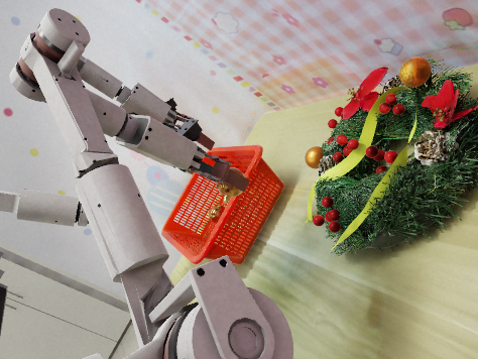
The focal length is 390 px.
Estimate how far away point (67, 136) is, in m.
0.38
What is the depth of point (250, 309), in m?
0.24
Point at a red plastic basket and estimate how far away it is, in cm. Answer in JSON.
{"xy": [237, 156], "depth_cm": 92.4}
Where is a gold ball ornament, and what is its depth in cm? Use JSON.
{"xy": [411, 76], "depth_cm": 51.0}
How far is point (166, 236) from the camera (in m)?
1.00
